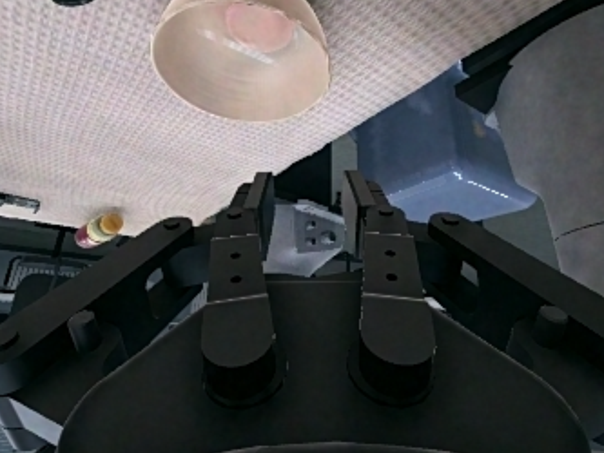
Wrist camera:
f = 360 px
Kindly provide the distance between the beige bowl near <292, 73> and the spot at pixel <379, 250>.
roughly 222 mm
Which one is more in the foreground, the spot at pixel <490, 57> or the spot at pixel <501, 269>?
The spot at pixel <501, 269> is closest.
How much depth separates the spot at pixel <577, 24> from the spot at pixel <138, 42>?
42 mm more distance.
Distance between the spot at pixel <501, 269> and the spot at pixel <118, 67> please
That's roughly 339 mm.
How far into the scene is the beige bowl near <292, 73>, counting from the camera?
266 mm or so.
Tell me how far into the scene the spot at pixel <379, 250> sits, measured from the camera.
Roughly 86 mm from the viewpoint.
